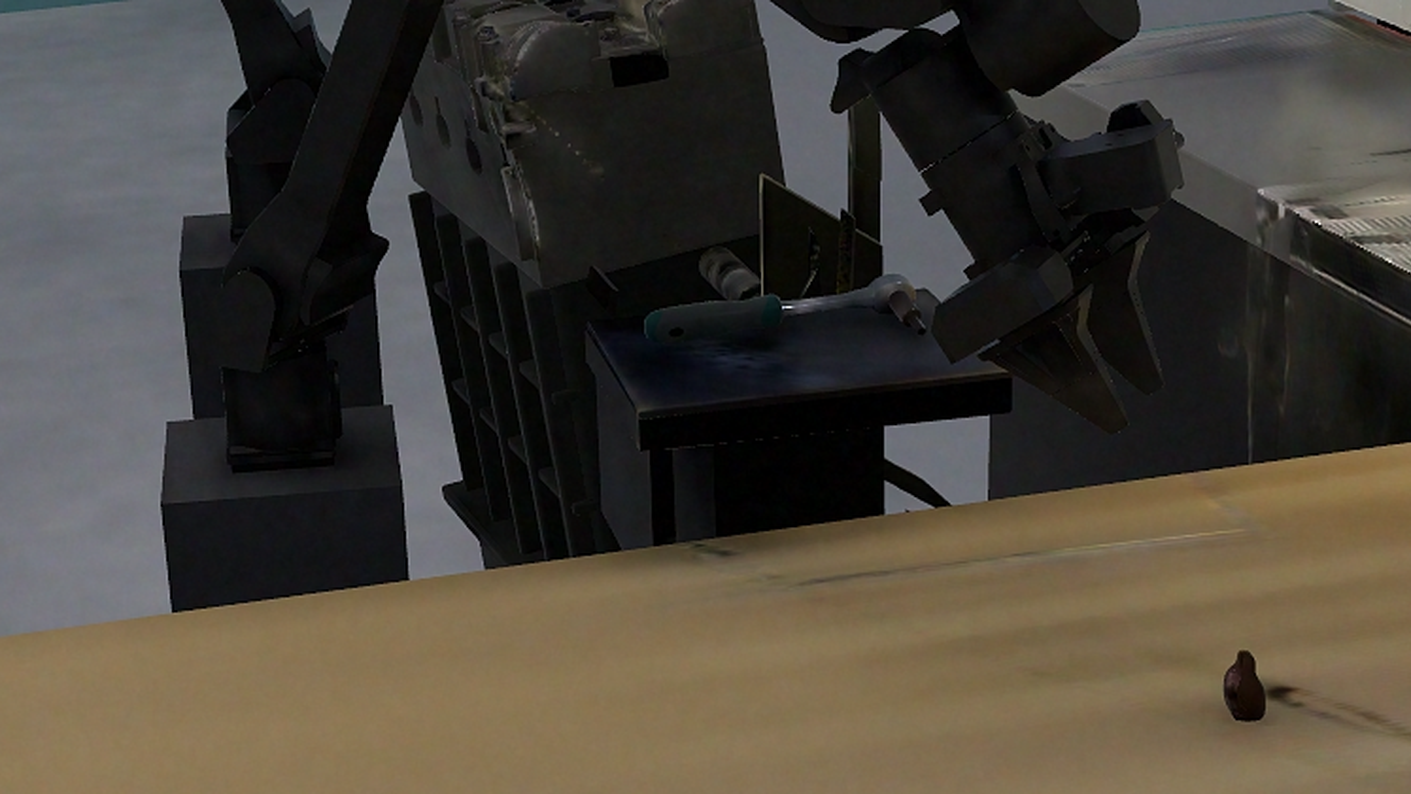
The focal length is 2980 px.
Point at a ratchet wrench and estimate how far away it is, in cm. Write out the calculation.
Pixel: (656, 329)
Edges: (651, 313), (913, 304)
Apparent size = √((913 - 651)² + (313 - 304)²) = 262 px
Actual size ≈ 15.1 cm
Depth = focal length × actual size / apparent size = 2980 × 15.1 / 262 = 171.7 cm
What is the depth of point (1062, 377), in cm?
143.5
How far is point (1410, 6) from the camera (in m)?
2.179
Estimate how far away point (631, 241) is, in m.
1.968
